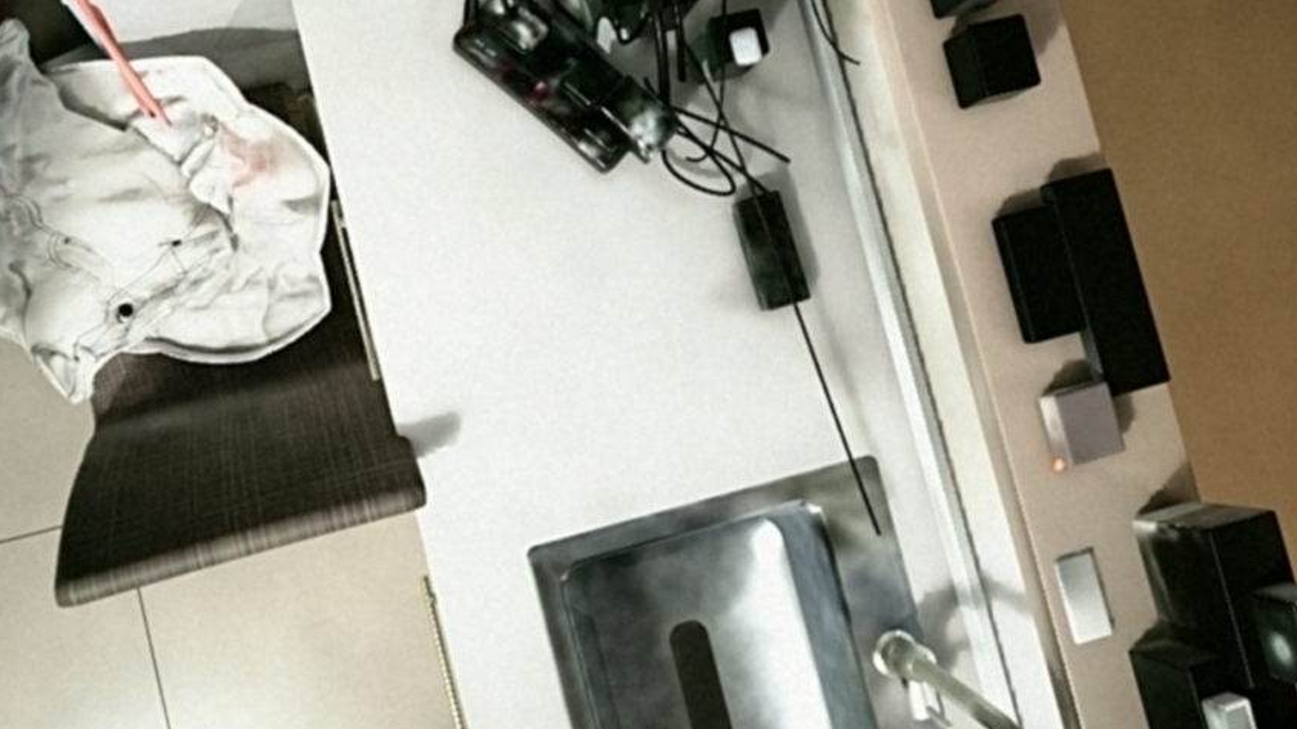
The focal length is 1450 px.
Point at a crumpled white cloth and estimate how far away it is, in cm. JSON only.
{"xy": [95, 234], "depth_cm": 170.2}
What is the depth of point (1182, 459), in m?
1.443
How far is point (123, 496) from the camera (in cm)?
157.3
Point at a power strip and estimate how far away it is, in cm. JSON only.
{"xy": [625, 115], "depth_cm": 160.5}
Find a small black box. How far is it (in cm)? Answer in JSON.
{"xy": [1001, 65], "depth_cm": 138.7}
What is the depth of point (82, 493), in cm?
159.6
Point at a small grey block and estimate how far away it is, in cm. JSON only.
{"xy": [1078, 409], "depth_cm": 139.7}
